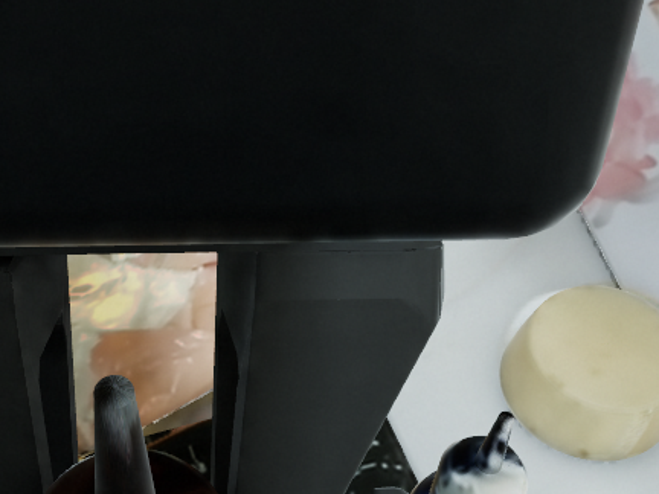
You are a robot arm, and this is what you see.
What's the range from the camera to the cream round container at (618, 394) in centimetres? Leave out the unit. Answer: 40.6
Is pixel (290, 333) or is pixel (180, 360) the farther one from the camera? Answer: pixel (180, 360)
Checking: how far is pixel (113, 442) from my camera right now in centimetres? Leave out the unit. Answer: 9.2
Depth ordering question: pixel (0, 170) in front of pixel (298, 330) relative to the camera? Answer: Yes
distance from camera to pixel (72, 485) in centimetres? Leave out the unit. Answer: 11.1
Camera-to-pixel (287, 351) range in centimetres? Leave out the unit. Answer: 11.7
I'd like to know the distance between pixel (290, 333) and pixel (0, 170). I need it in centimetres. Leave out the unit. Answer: 7.6
